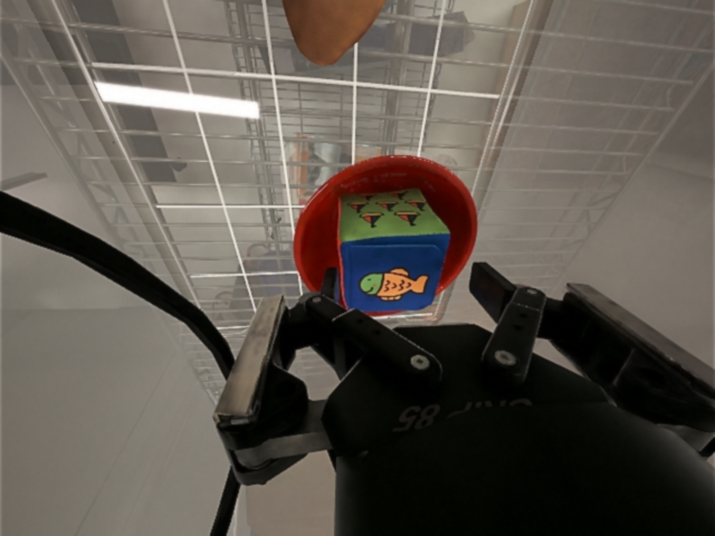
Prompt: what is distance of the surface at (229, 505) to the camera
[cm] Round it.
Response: 9

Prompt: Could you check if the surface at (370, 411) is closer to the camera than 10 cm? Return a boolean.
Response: True

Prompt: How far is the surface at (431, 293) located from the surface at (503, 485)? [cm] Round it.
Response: 17

